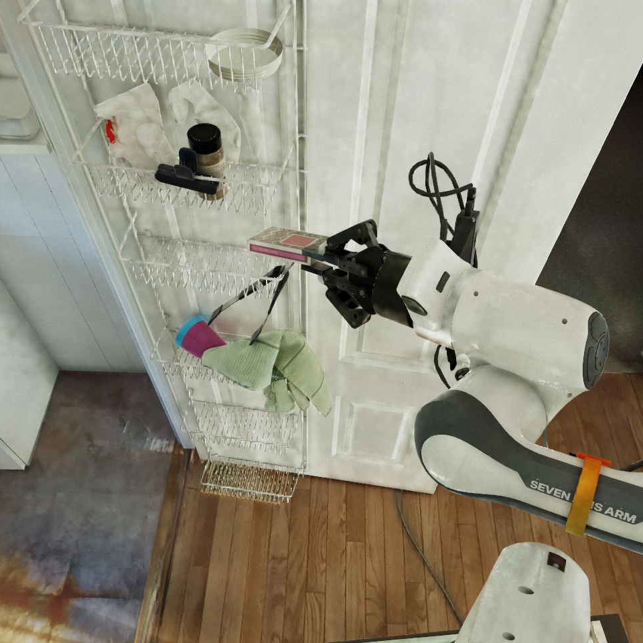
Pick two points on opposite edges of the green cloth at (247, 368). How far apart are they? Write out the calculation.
True size ≈ 24.6 cm
Endpoints: (203, 365), (324, 374)
Size in the image = √((324 - 203)² + (374 - 365)²) = 121 px
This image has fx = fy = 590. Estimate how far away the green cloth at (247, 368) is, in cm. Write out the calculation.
Distance = focal length × true size / size in the image = 590 × 24.6 / 121 = 120.0 cm
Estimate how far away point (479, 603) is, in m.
0.63
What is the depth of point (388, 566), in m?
1.77
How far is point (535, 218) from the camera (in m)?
0.91
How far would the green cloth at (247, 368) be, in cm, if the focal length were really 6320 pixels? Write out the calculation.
Distance = focal length × true size / size in the image = 6320 × 24.6 / 121 = 1284.9 cm
